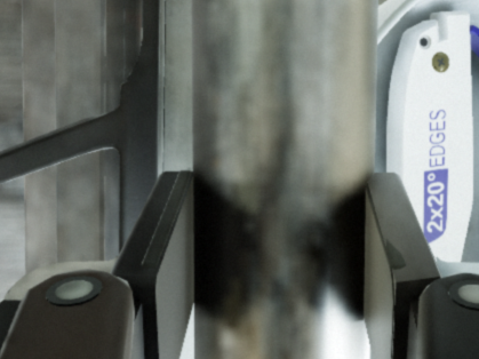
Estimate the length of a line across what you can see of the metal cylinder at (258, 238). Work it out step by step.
Real span ≈ 2.8 cm
Opposite edges: (194, 238), (364, 238)
Apparent span = 364 - 194 = 170 px
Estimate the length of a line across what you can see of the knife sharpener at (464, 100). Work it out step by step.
Real span ≈ 8.5 cm
Opposite edges: (464, 11), (464, 241)
Apparent span = 241 - 11 = 230 px
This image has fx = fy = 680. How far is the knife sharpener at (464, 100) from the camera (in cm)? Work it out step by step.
Distance from the camera = focal length * real span / apparent span = 680 * 8.5 / 230 = 25.1 cm
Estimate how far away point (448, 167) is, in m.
0.25
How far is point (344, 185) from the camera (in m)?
0.10
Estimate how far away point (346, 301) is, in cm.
10.8
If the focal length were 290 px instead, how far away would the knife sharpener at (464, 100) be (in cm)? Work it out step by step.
Distance from the camera = focal length * real span / apparent span = 290 * 8.5 / 230 = 10.7 cm
